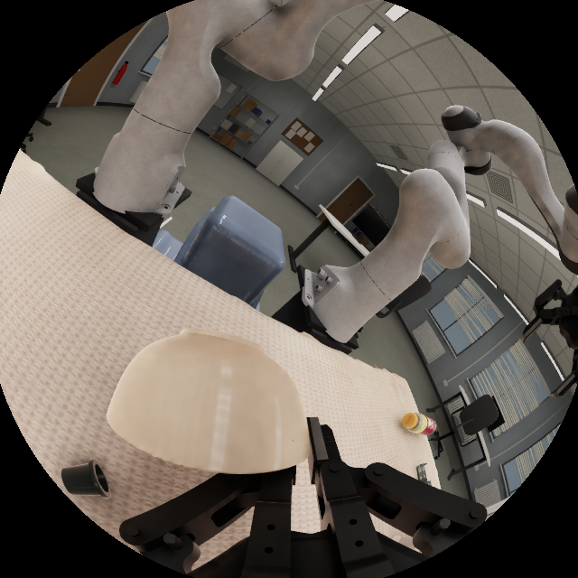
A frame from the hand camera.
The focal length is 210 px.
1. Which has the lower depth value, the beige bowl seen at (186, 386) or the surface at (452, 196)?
the beige bowl seen at (186, 386)
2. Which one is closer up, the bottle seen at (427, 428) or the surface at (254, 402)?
the surface at (254, 402)
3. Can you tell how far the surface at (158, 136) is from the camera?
about 18.5 cm
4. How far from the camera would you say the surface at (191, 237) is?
about 46.3 cm
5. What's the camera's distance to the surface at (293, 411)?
about 8.1 cm
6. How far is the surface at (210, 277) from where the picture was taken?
about 46.0 cm
